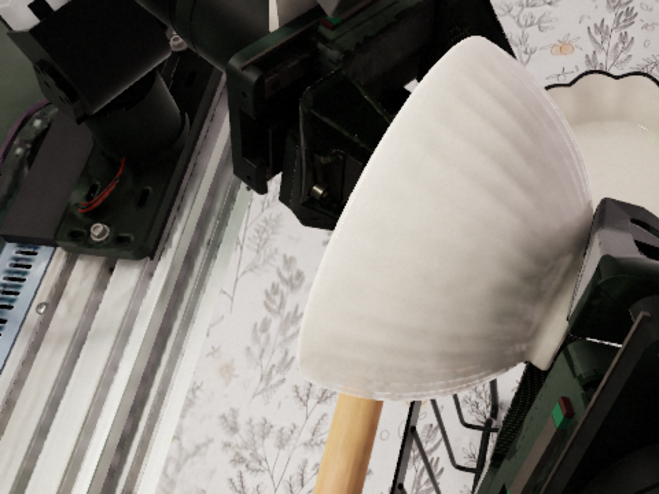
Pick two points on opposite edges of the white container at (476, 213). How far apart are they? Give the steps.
Actual size ~ 9.9 cm
Endpoints: (402, 400), (532, 76)
Size in the image = sqrt((532 - 402)**2 + (400 - 76)**2) = 349 px
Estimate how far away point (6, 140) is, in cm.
71.3
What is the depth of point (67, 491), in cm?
59.2
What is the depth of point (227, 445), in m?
0.590
